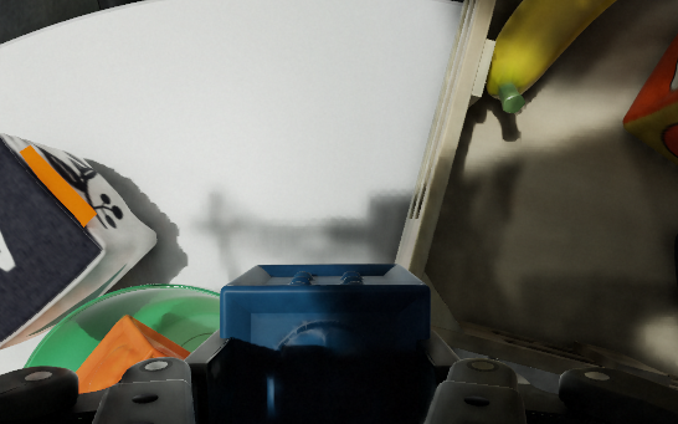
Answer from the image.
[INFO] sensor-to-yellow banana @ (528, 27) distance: 26.9 centimetres
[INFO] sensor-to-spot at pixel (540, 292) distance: 30.4 centimetres
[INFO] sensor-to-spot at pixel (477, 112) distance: 30.5 centimetres
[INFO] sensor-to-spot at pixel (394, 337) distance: 12.3 centimetres
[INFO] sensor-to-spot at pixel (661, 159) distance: 30.6 centimetres
